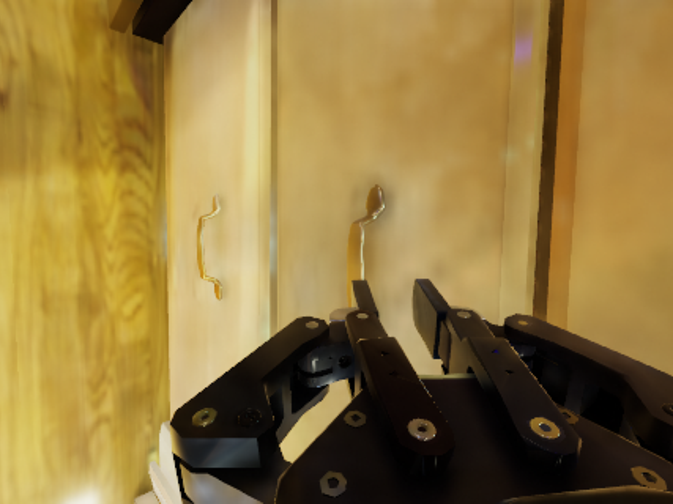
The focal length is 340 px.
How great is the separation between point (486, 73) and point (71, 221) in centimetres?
69.1

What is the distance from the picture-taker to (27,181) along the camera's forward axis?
1.846 ft

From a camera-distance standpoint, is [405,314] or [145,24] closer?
[405,314]

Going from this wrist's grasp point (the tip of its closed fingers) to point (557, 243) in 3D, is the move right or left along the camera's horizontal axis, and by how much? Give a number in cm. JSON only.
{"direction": "right", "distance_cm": 8.2}

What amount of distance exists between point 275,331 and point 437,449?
322 millimetres

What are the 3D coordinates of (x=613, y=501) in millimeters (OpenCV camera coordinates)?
(28, 25, 35)

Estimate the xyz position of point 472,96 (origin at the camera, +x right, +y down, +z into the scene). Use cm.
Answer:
(7.5, -8.7, 19.2)

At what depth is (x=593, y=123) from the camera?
0.154 meters

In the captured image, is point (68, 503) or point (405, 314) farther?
point (68, 503)

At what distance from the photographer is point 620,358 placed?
99 millimetres

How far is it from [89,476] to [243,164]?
0.687 meters

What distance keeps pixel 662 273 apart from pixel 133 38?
0.838 meters

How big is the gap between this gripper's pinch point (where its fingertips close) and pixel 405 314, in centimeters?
6.6

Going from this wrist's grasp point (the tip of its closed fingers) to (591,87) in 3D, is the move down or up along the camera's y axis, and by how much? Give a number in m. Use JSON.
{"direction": "up", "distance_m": 0.096}

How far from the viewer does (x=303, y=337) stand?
0.361 ft

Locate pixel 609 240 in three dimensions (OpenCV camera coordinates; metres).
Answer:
(0.120, -0.005, 0.152)

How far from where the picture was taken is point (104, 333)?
0.649 meters

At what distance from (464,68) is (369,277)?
0.145 m

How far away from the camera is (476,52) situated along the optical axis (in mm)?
190

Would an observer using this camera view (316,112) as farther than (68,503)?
No

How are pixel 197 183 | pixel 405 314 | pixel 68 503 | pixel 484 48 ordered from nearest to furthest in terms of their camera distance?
pixel 484 48, pixel 405 314, pixel 197 183, pixel 68 503

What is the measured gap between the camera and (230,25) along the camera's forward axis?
1.284 feet

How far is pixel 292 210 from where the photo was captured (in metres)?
0.321

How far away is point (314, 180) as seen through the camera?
0.295 meters

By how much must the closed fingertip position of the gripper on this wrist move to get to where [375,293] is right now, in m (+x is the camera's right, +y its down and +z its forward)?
(0.002, 0.007, 0.079)

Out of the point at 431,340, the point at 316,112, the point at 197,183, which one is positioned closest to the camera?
the point at 431,340

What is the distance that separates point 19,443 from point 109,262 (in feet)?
1.074
